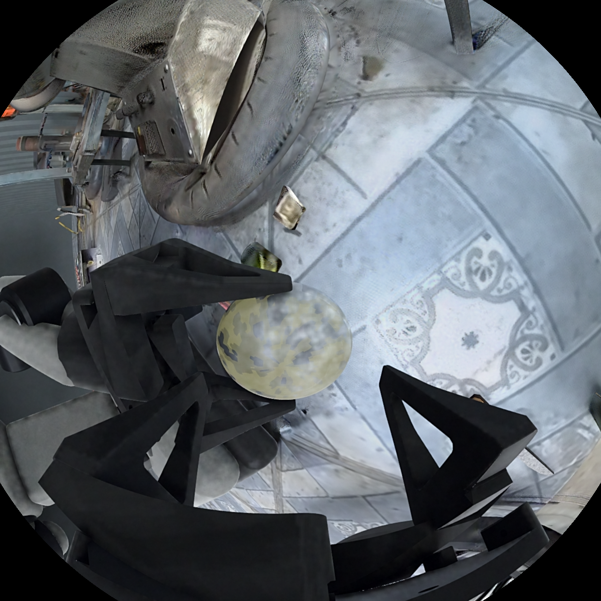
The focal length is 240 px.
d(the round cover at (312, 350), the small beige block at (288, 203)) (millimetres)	195
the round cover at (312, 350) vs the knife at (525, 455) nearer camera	round cover
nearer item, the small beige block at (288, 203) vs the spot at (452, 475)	spot at (452, 475)
